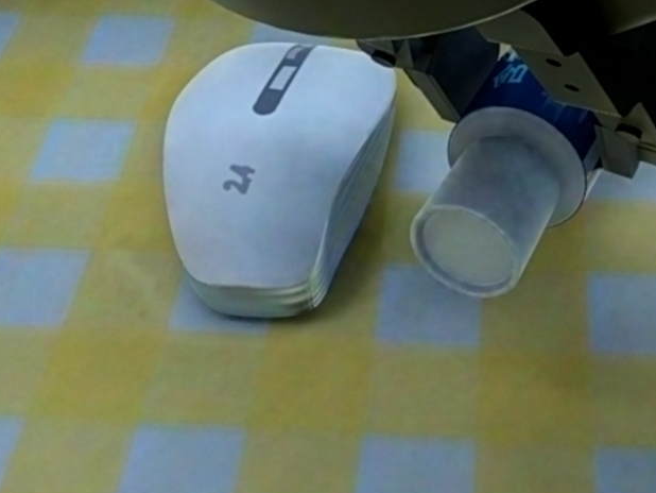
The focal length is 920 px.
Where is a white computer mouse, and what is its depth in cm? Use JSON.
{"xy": [243, 149], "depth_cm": 23.4}
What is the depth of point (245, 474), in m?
0.216
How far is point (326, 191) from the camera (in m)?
0.233
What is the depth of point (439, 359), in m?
0.235
